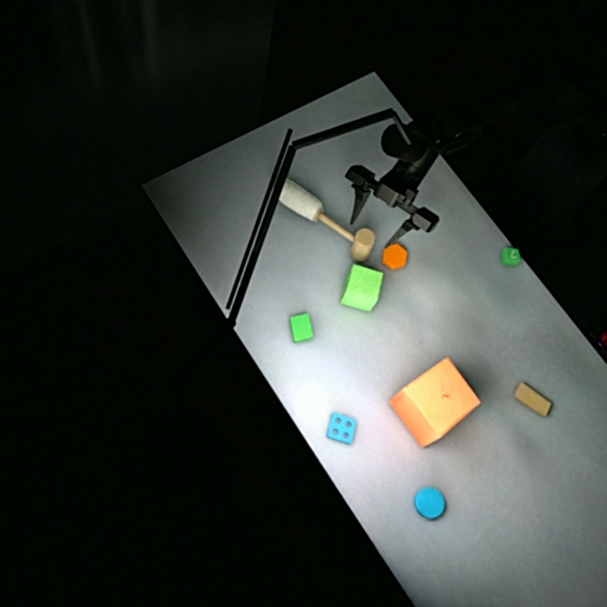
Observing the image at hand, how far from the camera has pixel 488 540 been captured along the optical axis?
3.738ft

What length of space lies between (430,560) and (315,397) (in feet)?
1.11

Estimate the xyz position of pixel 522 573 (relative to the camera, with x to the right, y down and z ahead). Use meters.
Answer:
(0.376, 0.462, 1.127)

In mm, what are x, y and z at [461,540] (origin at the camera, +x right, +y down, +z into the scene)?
(272, 409, 1132)

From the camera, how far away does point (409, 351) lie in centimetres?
125.1

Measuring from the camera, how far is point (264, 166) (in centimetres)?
135.9

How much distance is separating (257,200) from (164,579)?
0.92 m

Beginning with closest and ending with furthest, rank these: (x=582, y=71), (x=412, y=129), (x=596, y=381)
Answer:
1. (x=412, y=129)
2. (x=582, y=71)
3. (x=596, y=381)

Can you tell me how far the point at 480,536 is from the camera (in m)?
1.14

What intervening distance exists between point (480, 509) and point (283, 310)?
501 mm

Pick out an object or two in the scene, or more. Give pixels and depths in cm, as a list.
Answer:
- blue square block (342, 429): 116.4 cm
- orange hexagonal block (399, 254): 131.2 cm
- orange cube block (437, 417): 110.7 cm
- small tan rectangular block (535, 400): 124.0 cm
- wooden mallet (366, 238): 125.1 cm
- blue round disc (429, 505): 113.2 cm

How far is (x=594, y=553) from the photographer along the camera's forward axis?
1.16 meters

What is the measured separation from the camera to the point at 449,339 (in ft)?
4.18

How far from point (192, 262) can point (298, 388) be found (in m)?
0.31

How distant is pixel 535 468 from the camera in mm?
1202

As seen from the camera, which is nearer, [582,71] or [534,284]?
[582,71]

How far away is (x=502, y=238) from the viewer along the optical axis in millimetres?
1382

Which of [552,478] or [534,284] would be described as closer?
[552,478]
